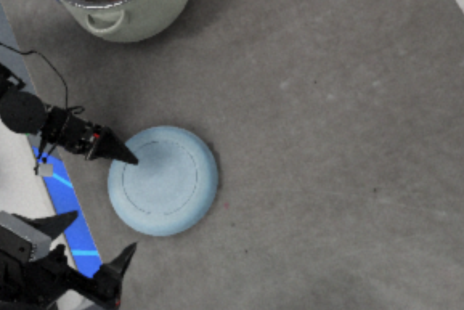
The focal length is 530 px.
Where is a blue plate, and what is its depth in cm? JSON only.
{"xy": [164, 175], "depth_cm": 91.4}
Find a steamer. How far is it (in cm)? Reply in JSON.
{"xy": [116, 12], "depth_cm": 90.1}
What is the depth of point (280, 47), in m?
0.971
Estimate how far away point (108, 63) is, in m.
1.021
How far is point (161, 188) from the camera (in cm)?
91.2
